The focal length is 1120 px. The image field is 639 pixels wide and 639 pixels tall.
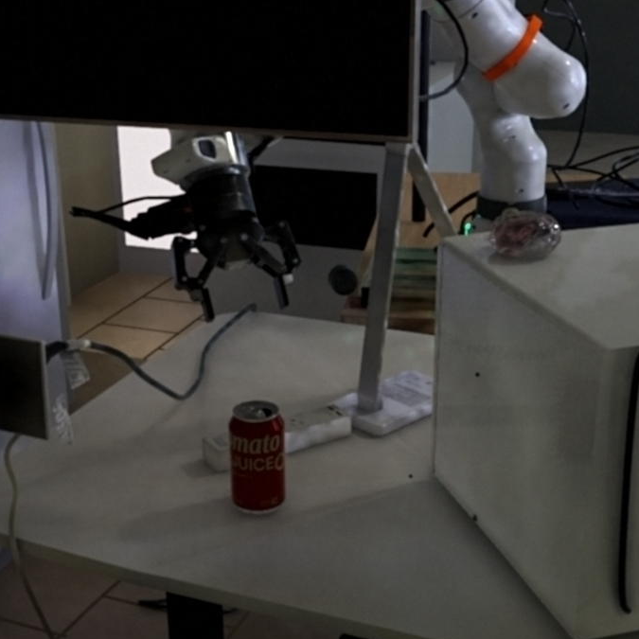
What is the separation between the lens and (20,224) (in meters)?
2.362

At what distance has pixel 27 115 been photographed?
103.6 cm

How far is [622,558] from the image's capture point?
1.008m

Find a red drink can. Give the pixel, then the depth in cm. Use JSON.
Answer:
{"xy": [253, 418], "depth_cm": 126.7}

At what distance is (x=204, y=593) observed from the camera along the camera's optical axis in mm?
1162

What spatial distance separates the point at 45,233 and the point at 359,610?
1.557m

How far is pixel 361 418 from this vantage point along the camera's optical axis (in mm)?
1507

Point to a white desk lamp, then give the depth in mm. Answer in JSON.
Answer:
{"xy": [390, 400], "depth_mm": 1562}

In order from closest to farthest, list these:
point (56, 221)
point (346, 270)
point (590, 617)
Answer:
1. point (590, 617)
2. point (346, 270)
3. point (56, 221)

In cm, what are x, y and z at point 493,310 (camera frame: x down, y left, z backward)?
(-0.8, -17.7, -114.5)

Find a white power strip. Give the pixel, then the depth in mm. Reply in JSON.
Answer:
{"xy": [296, 433], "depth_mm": 1443}

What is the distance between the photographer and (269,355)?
1.770 meters

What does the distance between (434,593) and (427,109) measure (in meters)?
1.480

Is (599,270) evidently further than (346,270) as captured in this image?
No

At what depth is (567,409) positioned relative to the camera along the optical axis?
3.324ft

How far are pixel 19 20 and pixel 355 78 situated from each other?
0.320 m

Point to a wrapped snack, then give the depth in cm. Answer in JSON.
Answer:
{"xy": [518, 233], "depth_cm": 117.9}

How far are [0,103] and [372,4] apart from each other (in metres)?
0.374

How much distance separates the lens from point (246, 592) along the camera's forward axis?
114.9cm

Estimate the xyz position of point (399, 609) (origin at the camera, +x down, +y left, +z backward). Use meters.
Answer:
(0.293, -0.081, -1.121)

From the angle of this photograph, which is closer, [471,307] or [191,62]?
[191,62]

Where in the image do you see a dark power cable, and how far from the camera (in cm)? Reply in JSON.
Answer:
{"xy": [131, 363], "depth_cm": 133.8}
